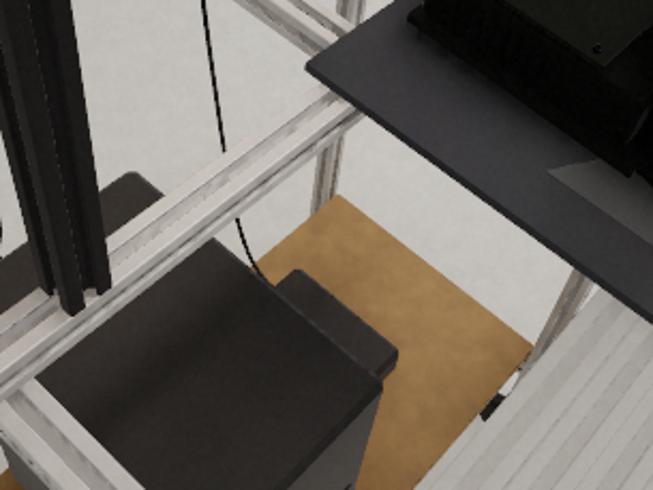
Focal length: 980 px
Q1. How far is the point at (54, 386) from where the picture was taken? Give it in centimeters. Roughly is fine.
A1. 63

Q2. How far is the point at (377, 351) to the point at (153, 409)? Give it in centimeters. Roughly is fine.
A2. 37

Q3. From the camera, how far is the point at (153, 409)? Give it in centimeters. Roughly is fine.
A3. 63

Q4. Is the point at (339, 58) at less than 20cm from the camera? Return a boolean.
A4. False

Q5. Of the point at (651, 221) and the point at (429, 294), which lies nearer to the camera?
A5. point at (651, 221)

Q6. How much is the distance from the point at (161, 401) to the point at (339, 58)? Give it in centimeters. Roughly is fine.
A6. 27

